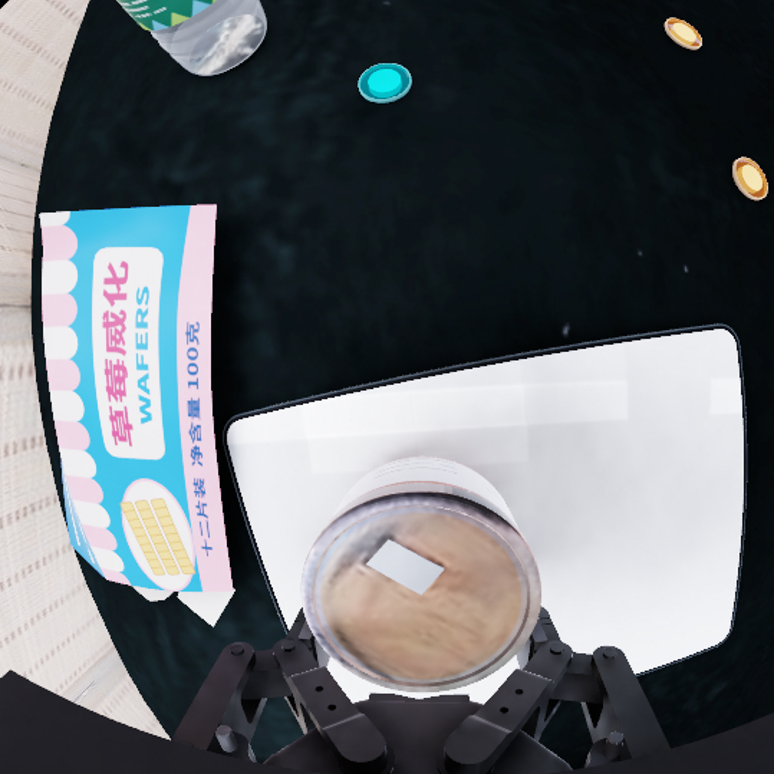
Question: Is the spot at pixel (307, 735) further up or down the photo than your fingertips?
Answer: The spot at pixel (307, 735) is further down in the photo.

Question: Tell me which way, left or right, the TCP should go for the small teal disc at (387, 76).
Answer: Pretty sure it's left.

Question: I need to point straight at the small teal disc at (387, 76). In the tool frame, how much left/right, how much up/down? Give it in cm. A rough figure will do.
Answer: Move the gripper 2 cm to the left and 27 cm up.

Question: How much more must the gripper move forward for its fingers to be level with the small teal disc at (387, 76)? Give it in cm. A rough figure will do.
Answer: Roughly 4 cm.

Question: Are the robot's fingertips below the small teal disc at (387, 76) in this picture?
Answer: Yes.

